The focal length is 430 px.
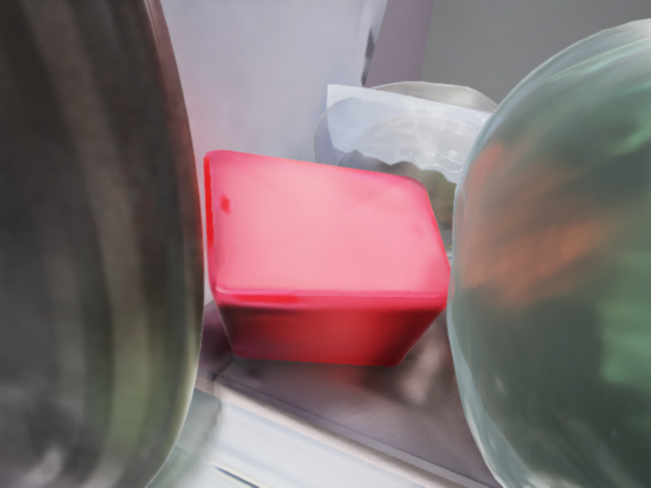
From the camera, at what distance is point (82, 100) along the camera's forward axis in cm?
13.0

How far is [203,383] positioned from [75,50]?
138mm

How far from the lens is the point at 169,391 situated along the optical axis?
17.6cm

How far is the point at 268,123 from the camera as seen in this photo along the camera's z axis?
1.027ft

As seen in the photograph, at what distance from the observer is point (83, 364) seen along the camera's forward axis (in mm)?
176

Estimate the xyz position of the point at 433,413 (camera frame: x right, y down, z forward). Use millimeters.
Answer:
(46, 71, 180)

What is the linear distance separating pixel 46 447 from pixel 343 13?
0.362 metres

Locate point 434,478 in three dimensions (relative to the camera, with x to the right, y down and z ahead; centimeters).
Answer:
(4.0, 8.5, 15.6)

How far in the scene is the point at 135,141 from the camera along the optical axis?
13.4 cm

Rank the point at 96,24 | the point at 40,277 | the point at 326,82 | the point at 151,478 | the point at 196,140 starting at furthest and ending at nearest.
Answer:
the point at 326,82, the point at 196,140, the point at 151,478, the point at 40,277, the point at 96,24

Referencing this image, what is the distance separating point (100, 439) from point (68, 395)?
0.086 feet

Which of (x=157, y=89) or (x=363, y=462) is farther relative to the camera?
(x=363, y=462)

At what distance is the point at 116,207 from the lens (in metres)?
0.141

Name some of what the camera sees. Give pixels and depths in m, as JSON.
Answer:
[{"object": "red plastic box", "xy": [354, 282], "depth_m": 0.172}]

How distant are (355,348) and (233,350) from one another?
2.24 inches

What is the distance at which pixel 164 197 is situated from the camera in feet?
0.460

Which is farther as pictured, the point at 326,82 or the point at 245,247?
the point at 326,82

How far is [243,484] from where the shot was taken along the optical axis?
22.7 cm
